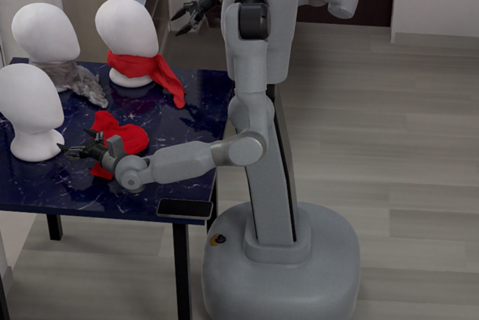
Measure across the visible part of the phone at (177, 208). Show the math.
Actual size ≈ 15.8 cm
Edge pixels: (157, 207), (211, 211)
Size in pixels = √((211 - 157)² + (211 - 207)²) = 54 px
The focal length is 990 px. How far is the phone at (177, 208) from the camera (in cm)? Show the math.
Depth = focal length × actual size / size in pixels = 990 × 15.8 / 54 = 289.7 cm
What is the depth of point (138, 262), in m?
3.830
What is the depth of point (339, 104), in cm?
472.6
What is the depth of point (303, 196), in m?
4.174
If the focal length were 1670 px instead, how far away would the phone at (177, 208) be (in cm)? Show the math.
Depth = focal length × actual size / size in pixels = 1670 × 15.8 / 54 = 488.6 cm
